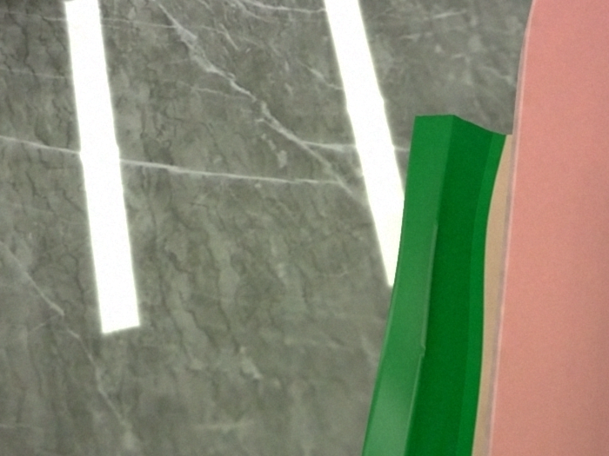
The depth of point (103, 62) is 0.44 m.
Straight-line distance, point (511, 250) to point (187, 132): 0.27 m.
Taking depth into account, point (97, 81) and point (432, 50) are 0.18 m apart.
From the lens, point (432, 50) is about 0.41 m away.
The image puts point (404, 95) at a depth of 0.41 m.
